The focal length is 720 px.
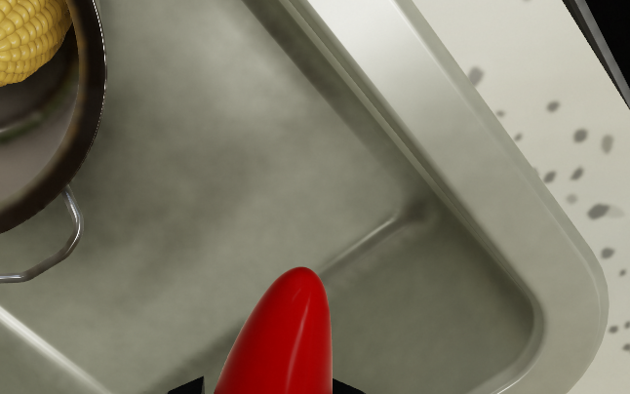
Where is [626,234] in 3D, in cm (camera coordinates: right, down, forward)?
(7.3, 0.9, 17.4)

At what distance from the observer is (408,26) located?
138mm

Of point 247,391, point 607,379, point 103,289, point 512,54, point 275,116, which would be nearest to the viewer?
point 247,391

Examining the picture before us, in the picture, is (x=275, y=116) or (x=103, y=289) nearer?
(x=275, y=116)

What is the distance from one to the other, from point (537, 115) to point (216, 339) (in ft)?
0.479

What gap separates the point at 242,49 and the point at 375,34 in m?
0.078

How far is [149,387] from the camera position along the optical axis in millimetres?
262

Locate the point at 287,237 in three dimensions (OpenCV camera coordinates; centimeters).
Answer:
(-0.9, 1.3, 24.0)

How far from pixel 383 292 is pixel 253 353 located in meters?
0.112

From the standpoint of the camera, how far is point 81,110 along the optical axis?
0.161 meters

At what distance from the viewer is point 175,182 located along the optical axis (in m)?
0.225

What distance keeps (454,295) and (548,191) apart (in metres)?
0.060

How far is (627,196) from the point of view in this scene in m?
0.169

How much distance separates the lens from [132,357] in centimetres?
25.4

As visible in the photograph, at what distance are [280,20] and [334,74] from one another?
0.073ft

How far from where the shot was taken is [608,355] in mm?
192

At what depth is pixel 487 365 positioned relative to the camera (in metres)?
0.191

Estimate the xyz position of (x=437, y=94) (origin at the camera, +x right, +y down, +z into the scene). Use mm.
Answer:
(24, -21, 145)

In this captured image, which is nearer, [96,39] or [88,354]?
[96,39]

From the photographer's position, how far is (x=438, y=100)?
0.146m

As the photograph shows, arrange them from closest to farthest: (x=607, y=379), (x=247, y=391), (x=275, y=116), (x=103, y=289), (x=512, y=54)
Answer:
(x=247, y=391) < (x=512, y=54) < (x=607, y=379) < (x=275, y=116) < (x=103, y=289)

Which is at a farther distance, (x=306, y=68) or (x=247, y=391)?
(x=306, y=68)

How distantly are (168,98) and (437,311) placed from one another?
0.101 meters
